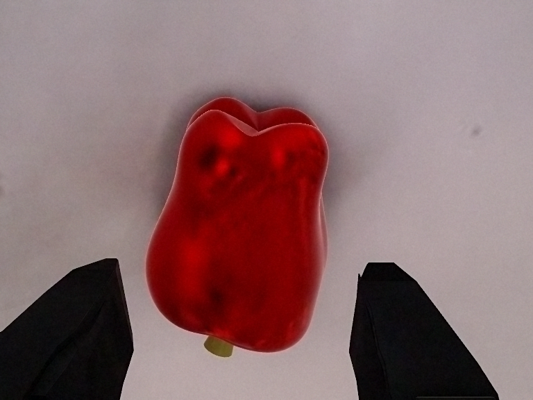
> Tell me how long the red bell pepper is, end to end.
[a] 14 centimeters
[b] 8 centimeters
[c] 2 centimeters
[d] 4 centimeters
b
> will need to grip the red bell pepper, how wide is it
[a] 5 centimeters
[b] 9 centimeters
a
> Distance of the red bell pepper from the lens?
[a] 11 centimeters
[b] 16 centimeters
a
